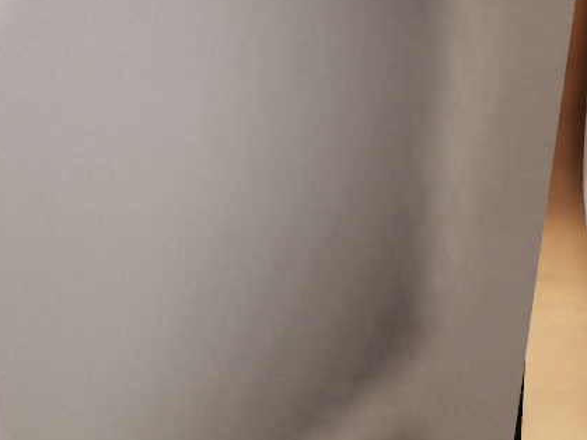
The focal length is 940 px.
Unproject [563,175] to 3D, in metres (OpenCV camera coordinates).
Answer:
(0.079, -0.013, 0.280)

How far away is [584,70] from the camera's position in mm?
276

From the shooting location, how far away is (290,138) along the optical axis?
3.3 cm

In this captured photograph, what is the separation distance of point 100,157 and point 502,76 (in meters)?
0.01

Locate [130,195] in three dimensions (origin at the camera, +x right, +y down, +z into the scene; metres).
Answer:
(-0.006, -0.001, 0.034)

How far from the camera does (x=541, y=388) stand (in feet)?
0.95

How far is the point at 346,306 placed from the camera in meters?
0.04

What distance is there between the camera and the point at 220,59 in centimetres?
3.1

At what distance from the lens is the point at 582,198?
282 millimetres

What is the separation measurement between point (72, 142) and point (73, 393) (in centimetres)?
1.1

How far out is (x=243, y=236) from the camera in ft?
0.11

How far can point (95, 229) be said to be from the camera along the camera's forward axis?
1.35 inches

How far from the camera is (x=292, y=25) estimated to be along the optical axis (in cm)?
3.1

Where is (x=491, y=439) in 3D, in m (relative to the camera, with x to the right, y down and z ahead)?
(0.008, 0.009, 0.039)
